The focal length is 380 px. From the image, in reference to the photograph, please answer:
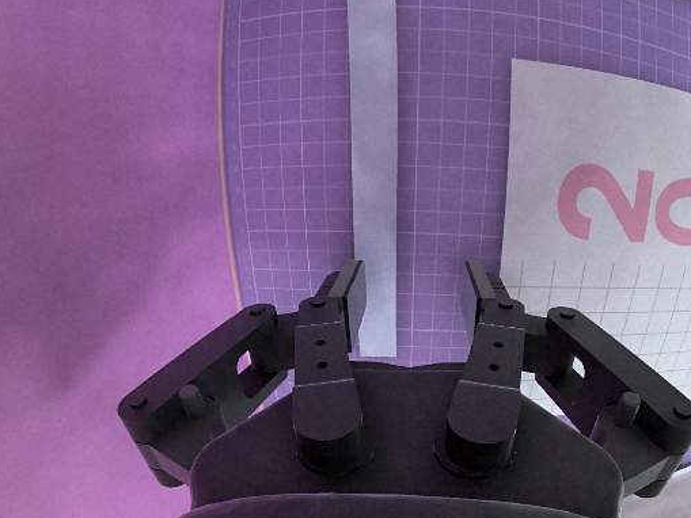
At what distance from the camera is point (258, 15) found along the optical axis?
14.5cm

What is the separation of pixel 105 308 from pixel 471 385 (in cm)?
10.8

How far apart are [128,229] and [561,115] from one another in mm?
170

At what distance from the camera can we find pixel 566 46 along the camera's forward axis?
0.124m

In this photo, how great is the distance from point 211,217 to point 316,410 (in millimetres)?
122

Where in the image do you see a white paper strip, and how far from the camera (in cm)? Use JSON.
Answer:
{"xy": [382, 65], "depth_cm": 14.2}

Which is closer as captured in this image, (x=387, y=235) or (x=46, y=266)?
(x=46, y=266)

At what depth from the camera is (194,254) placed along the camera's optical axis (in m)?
0.152

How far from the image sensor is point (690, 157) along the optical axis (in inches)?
4.79

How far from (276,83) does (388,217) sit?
0.258ft

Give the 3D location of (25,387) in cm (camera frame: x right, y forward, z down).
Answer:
(-8.6, 7.1, 3.0)

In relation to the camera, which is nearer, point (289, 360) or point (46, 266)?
point (46, 266)

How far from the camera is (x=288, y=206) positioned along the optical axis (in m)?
0.173

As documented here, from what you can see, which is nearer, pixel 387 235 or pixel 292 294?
pixel 387 235

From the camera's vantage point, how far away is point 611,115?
0.127 metres

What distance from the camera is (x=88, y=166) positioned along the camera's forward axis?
93mm

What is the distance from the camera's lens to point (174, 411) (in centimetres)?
7.9

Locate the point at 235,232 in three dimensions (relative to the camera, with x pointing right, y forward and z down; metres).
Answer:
(-0.055, 0.183, -0.013)
